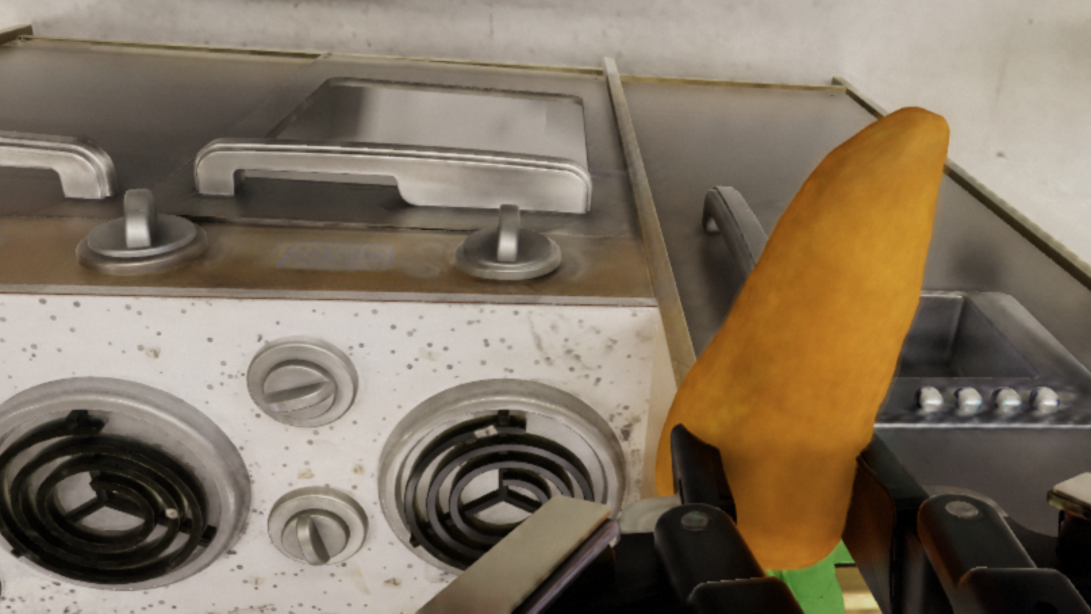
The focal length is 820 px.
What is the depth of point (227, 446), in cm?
42.7
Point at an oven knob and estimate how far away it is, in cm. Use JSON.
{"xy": [130, 237], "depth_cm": 41.5}
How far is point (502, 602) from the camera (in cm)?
9.4
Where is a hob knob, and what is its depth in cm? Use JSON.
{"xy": [325, 532], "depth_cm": 44.6}
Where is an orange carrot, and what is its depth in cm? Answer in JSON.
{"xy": [879, 226], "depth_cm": 11.7}
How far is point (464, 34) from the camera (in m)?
0.912
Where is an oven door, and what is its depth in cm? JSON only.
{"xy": [322, 118], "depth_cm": 69.7}
